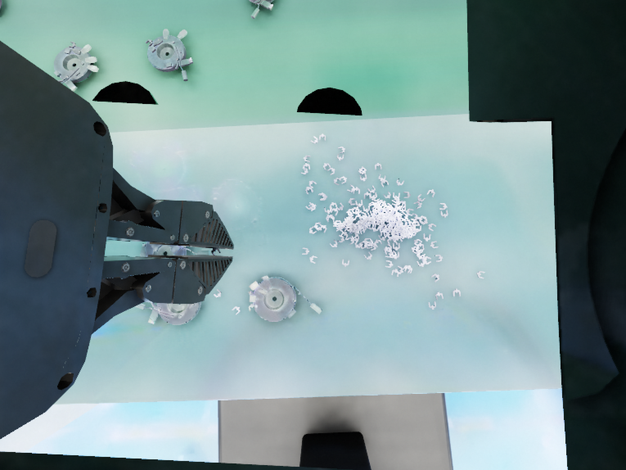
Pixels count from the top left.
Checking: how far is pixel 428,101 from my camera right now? That's 25.7 centimetres.
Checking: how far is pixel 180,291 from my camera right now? That's 13.3 centimetres.
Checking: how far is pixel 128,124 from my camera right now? That's 26.3 centimetres.
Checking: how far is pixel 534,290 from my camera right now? That's 23.0 centimetres.
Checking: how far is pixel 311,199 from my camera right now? That's 24.6 centimetres.
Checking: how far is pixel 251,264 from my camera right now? That's 24.0 centimetres.
